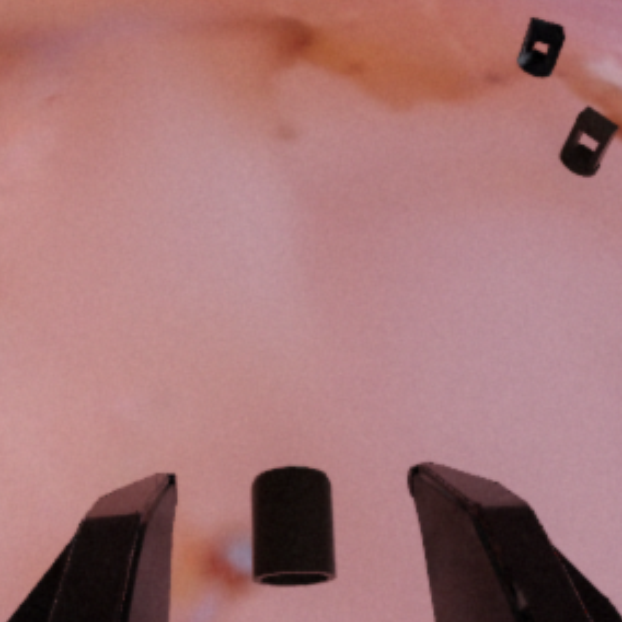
the dark hollow cylinder at (x=285, y=550) → the spot at (x=572, y=605) length: 2 inches
the spot at (x=266, y=548) → the spot at (x=502, y=612) length: 2 inches
the spot at (x=68, y=620) → the spot at (x=594, y=132) length: 7 inches
deeper object, the spot at (x=594, y=132) vs the dark hollow cylinder at (x=285, y=550): The spot at (x=594, y=132)
the spot at (x=329, y=577) distance from viewpoint: 4 inches
more distant: the spot at (x=68, y=620) or the spot at (x=158, y=603): The spot at (x=158, y=603)
